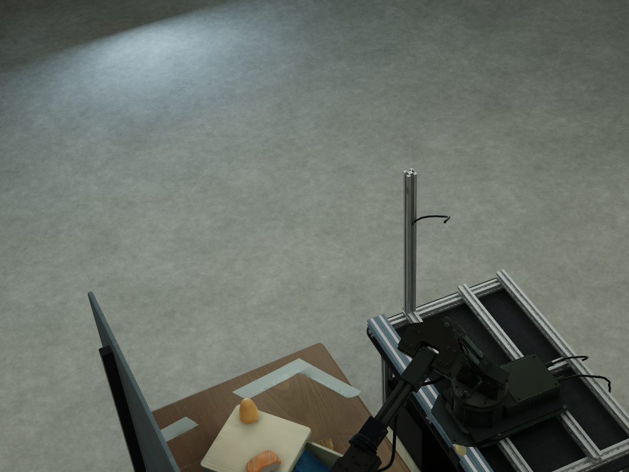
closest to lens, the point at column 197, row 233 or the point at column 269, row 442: the point at column 269, row 442
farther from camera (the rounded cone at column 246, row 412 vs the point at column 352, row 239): the point at column 352, row 239
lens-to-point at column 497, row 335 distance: 2.12 metres
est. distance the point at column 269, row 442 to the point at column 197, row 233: 1.64 metres
